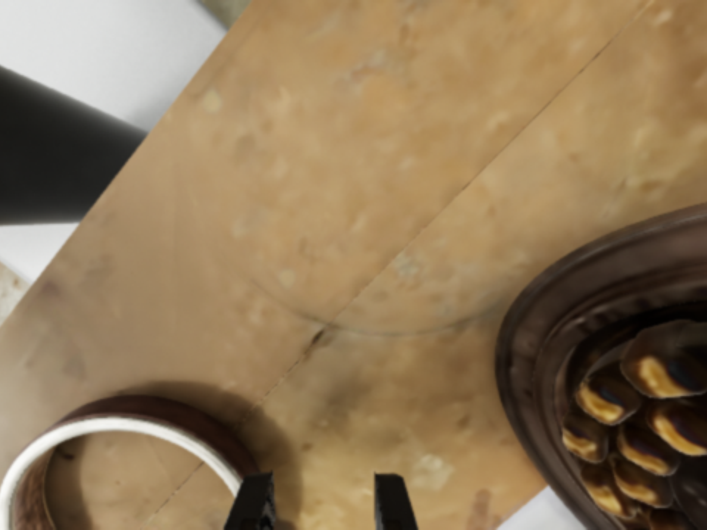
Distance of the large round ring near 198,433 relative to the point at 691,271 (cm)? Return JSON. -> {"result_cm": 24.0}
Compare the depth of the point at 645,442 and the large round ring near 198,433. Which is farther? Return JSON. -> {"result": "large round ring near 198,433"}
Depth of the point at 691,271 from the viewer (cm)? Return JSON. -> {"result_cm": 11.1}
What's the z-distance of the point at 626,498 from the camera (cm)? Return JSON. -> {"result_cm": 14.2}
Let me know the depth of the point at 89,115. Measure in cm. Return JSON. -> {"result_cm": 26.0}
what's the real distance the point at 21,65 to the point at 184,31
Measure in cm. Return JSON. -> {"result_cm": 22.1}
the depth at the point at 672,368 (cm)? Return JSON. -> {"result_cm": 10.8}
